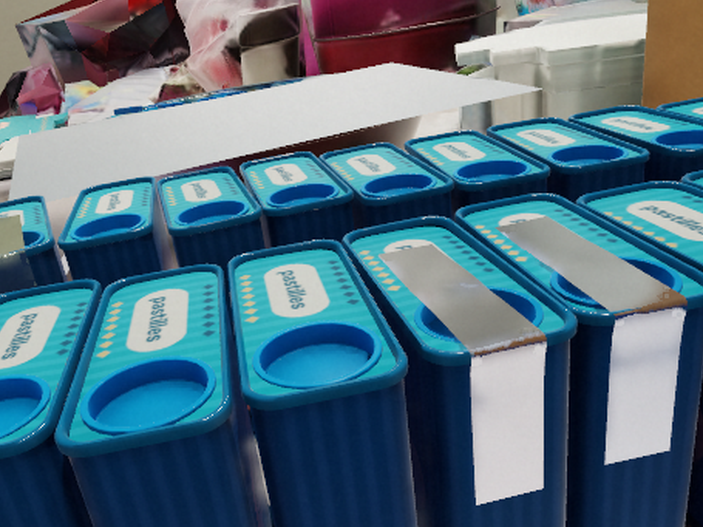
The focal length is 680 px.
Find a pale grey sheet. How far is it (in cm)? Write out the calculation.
Pixel: (308, 116)
Opposite edges: (12, 173), (484, 78)
Apparent span = √((484 − 12)² + (173 − 78)²) = 481 px
Actual span ≈ 35.3 cm
Distance = focal length × actual span / apparent span = 680 × 35.3 / 481 = 49.9 cm
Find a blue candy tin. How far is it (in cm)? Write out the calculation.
Pixel: (365, 501)
Opposite edges: (258, 447), (407, 430)
Apparent span = √((407 − 258)² + (447 − 430)²) = 150 px
Actual span ≈ 3.1 cm
Distance = focal length × actual span / apparent span = 680 × 3.1 / 150 = 14.1 cm
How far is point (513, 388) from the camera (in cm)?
14.2
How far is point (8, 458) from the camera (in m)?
0.130
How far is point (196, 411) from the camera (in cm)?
13.3
